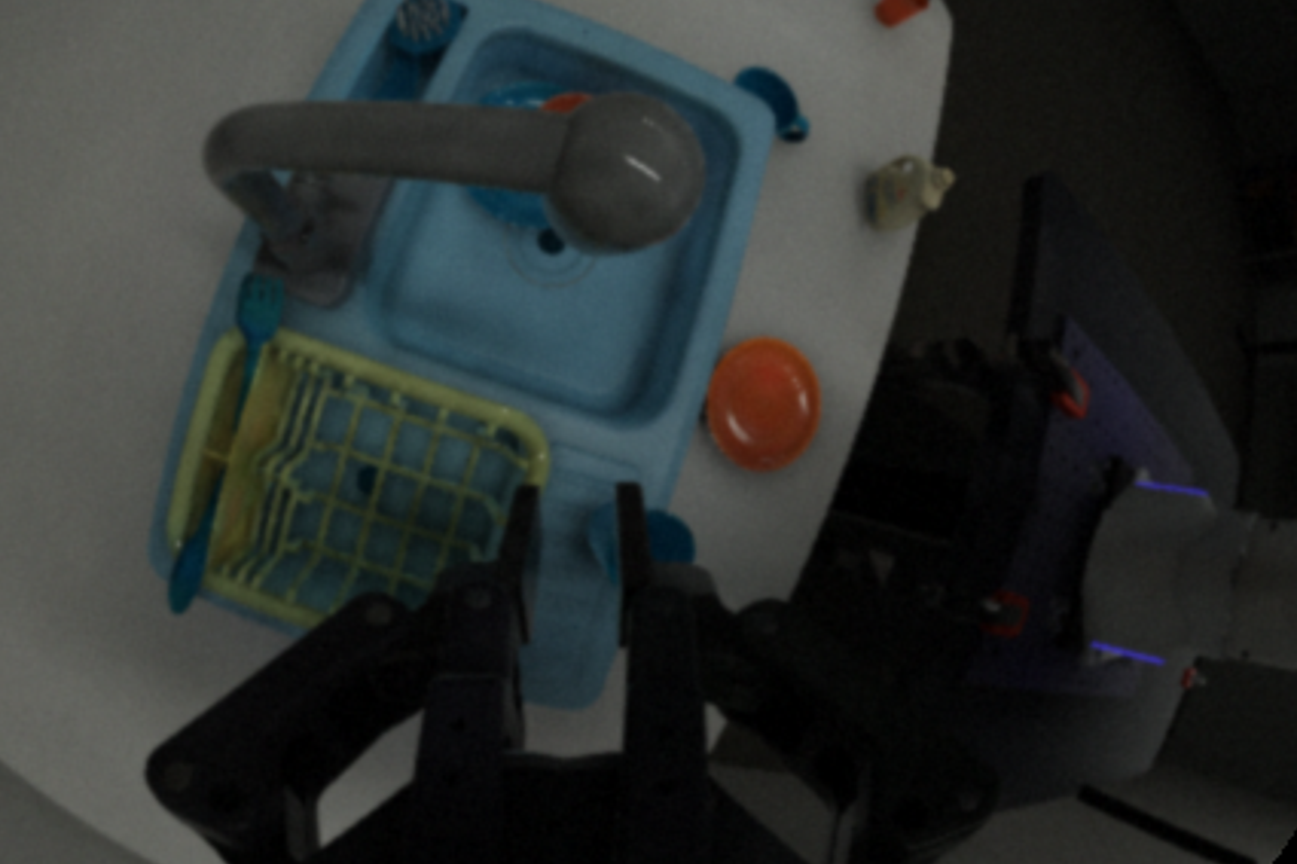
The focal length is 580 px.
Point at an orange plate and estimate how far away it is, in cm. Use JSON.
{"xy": [752, 380], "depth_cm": 42.4}
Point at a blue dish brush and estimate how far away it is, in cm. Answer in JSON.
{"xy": [419, 38], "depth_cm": 28.1}
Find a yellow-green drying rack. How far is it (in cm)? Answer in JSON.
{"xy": [248, 486], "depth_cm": 26.6}
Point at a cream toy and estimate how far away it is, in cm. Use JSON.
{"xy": [895, 190], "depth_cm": 42.7}
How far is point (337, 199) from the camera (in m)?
0.25
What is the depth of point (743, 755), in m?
1.11
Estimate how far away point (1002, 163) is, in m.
1.44
